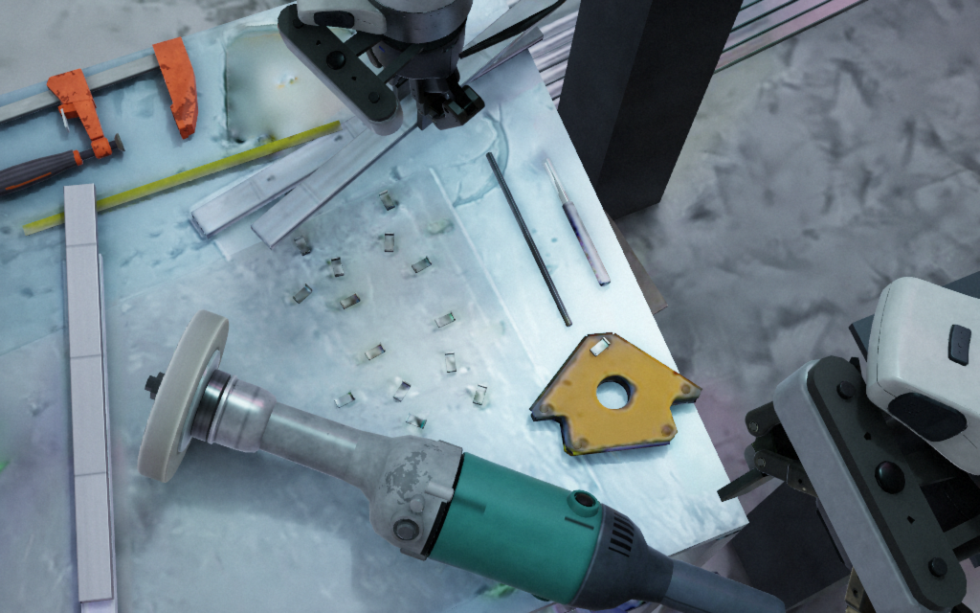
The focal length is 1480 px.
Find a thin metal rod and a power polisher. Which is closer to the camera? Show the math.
Thin metal rod: pixel (542, 267), depth ~ 127.6 cm
Power polisher: pixel (195, 398), depth ~ 111.6 cm
Comparison: 111.6 < 127.6
Closer: power polisher
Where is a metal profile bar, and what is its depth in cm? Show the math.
Position in the image: (85, 326)
Edge pixels: (81, 184), (96, 601)
Size in the image = sqrt((96 - 81)**2 + (601 - 184)**2) = 417 px
Actual size ~ 35.3 cm
Depth = focal length * actual size / size in the image = 1480 * 35.3 / 417 = 125.3 cm
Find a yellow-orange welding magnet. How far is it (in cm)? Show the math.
Position in the image: (665, 389)
Edge pixels: (557, 371), (669, 443)
Size in the image = sqrt((669 - 557)**2 + (443 - 371)**2) = 133 px
Actual size ~ 11.0 cm
Depth = focal length * actual size / size in the image = 1480 * 11.0 / 133 = 122.4 cm
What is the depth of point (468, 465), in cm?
112.8
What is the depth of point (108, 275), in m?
1.259
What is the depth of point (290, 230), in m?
1.236
